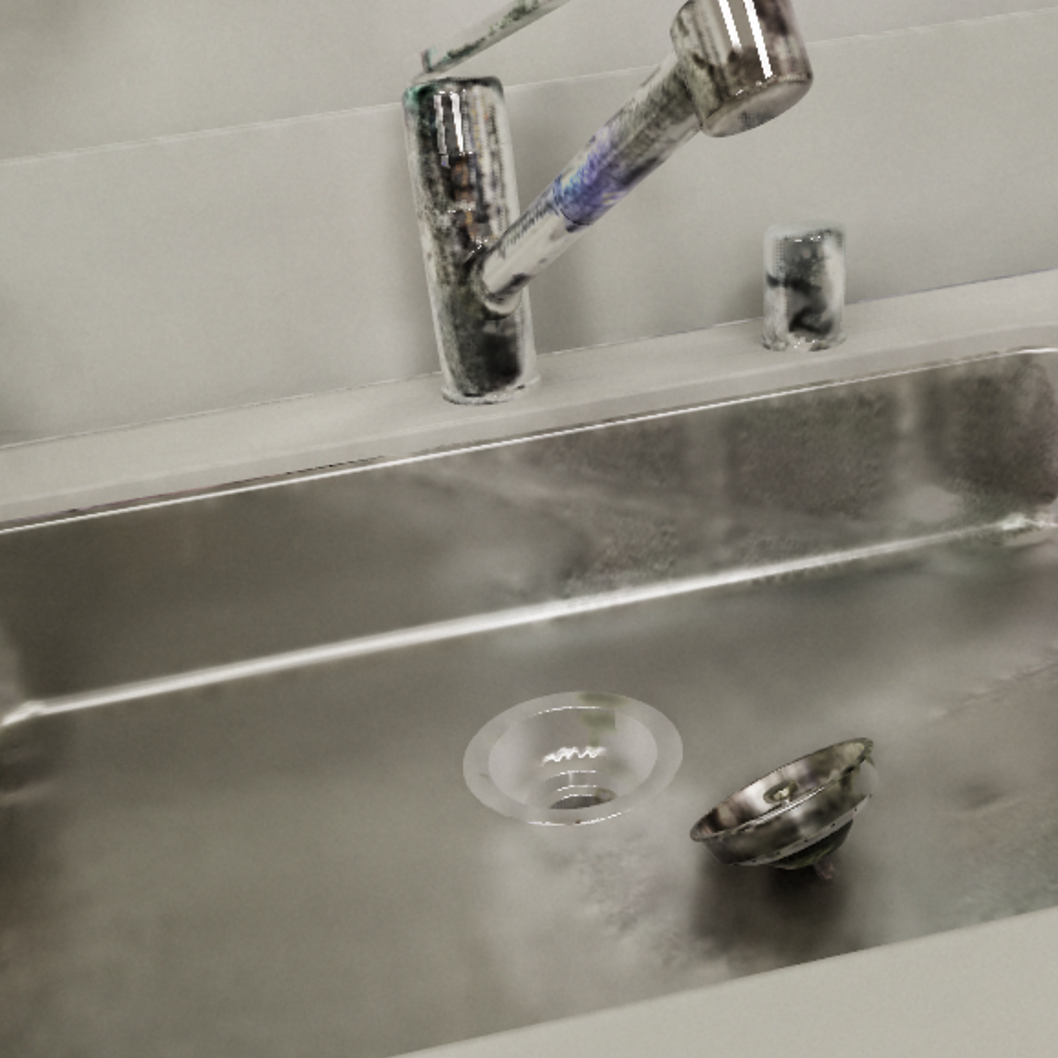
Does a 4 cm opening suffice to grasp the sink strainer across its width?
Answer:
Nope
Where along the depth axis is the sink strainer, counting from the camera?
Answer:
41.1 cm
